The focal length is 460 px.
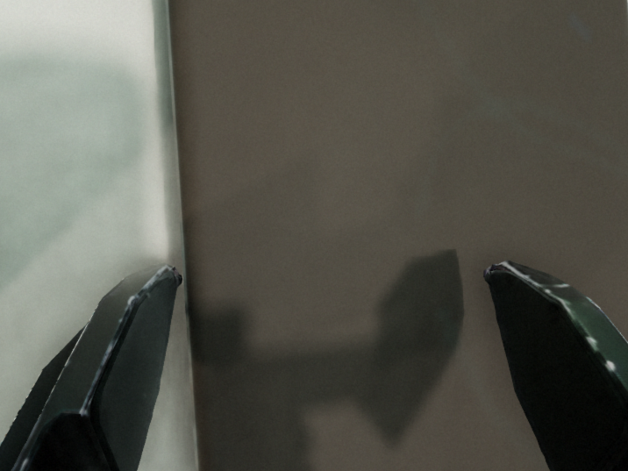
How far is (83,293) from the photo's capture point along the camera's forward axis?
4.64 inches

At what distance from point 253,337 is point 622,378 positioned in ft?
0.240

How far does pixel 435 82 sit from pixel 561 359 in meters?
0.080

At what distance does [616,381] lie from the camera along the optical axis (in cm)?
7.7

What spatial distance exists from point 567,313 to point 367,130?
0.213 feet

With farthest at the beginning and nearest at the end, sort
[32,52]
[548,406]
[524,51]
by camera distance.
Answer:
[524,51], [32,52], [548,406]

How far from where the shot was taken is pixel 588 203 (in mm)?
150

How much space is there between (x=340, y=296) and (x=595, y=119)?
102 mm

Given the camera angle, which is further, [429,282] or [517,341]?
[429,282]

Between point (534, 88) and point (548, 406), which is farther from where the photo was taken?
point (534, 88)

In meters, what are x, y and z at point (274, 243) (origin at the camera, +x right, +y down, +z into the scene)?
(-0.010, 0.002, 0.115)

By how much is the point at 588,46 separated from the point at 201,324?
0.146 metres

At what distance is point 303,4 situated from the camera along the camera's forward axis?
0.396ft

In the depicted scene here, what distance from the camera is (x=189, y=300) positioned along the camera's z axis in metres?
0.111

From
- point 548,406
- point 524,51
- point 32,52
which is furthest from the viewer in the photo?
point 524,51

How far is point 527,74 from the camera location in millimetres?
145

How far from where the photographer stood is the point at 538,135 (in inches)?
5.70

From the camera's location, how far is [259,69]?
0.116 metres

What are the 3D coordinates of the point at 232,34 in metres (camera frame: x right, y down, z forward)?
(-0.021, -0.050, 0.114)

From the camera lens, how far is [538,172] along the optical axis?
0.144m

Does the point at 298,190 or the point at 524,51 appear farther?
the point at 524,51

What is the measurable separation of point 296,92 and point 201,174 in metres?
0.033

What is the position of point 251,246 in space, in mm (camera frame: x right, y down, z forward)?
(-16, 3, 113)
